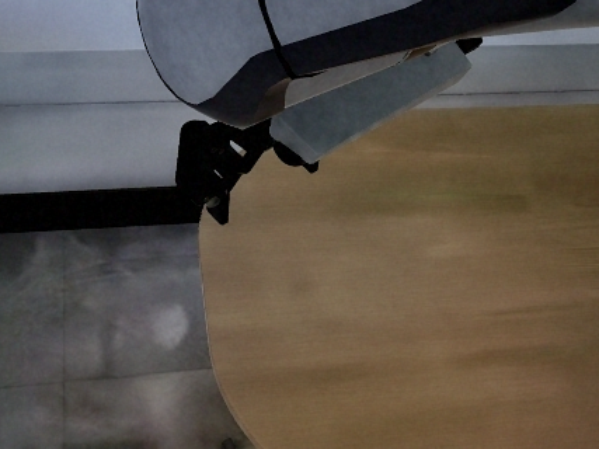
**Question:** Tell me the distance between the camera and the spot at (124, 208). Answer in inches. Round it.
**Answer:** 55 inches.

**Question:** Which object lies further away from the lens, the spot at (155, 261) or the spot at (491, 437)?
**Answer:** The spot at (155, 261).

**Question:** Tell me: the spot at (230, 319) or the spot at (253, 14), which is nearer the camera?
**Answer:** The spot at (253, 14).

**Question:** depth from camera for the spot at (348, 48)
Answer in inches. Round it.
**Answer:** 12 inches.

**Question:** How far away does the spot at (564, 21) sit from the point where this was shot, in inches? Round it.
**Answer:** 10 inches.

